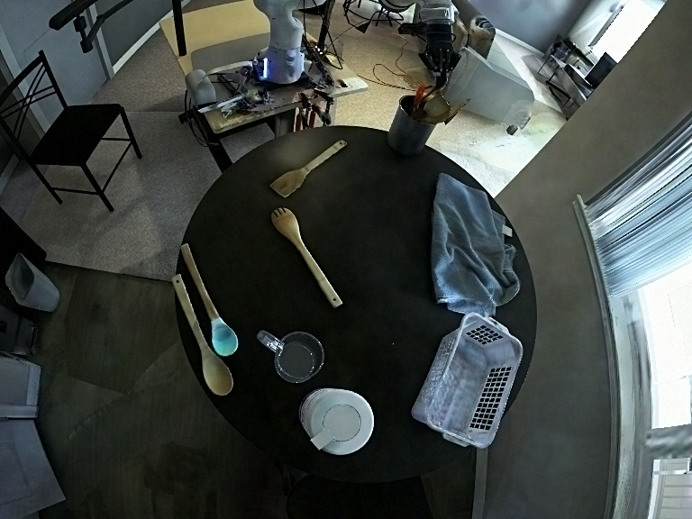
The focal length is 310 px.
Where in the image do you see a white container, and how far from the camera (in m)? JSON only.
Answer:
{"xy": [350, 423], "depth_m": 0.437}

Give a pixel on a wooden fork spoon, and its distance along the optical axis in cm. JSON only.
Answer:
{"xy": [289, 221], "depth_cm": 78.2}

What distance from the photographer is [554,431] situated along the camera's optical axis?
895 millimetres

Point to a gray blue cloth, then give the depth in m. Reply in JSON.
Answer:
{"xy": [476, 265], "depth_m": 0.833}

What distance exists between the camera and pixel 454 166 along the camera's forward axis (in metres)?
1.013

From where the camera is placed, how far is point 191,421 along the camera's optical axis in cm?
114.4

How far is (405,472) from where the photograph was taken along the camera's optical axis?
59.2cm

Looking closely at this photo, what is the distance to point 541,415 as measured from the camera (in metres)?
0.993

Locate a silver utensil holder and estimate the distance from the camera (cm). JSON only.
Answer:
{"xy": [405, 135], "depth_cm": 90.1}

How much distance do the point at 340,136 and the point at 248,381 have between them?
77.3 cm

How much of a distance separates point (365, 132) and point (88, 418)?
5.888 ft

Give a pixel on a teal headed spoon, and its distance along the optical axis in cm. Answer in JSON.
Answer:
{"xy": [222, 343], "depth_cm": 62.5}

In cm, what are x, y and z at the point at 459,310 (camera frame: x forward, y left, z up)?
(78.5, -30.6, -13.7)

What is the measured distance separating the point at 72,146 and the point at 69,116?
0.306 metres

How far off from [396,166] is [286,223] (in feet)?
1.352

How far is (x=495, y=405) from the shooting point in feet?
2.287

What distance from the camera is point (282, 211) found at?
0.791 meters

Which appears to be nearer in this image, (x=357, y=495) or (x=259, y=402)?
(x=259, y=402)

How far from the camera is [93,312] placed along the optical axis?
1.210 meters

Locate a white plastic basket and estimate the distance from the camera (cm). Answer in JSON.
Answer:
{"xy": [457, 374], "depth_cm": 71.4}

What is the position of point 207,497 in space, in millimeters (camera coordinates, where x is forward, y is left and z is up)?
(1007, 625, -1078)

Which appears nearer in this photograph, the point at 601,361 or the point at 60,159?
the point at 601,361
